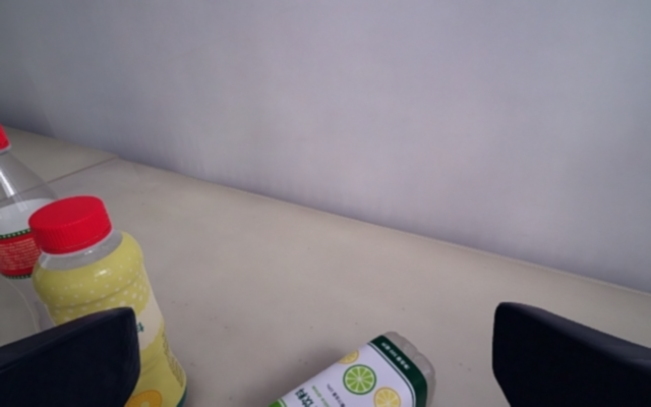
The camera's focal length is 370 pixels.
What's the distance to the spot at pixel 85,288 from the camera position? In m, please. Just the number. 0.218
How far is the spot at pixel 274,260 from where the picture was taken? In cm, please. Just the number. 49.2
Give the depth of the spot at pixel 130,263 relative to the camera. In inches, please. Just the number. 9.3
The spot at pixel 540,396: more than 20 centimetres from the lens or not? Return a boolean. False
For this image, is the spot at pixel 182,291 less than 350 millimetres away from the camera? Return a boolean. False
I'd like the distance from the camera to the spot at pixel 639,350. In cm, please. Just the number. 6.5
